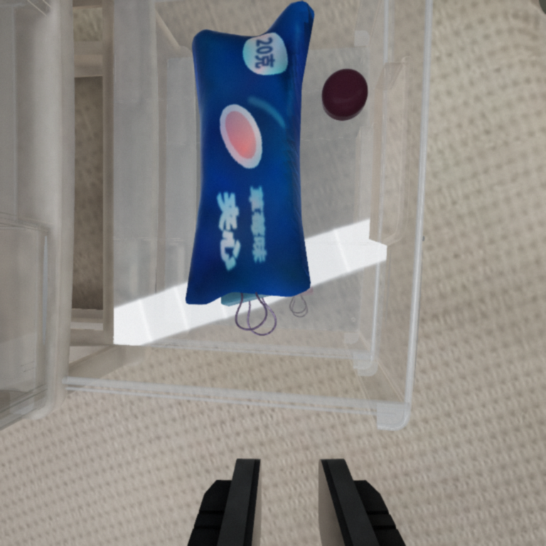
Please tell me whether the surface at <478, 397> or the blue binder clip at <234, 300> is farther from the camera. The surface at <478, 397>.
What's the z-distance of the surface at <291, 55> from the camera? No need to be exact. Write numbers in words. Fourteen centimetres.
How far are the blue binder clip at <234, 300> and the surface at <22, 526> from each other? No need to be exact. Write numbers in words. Thirty-one centimetres.
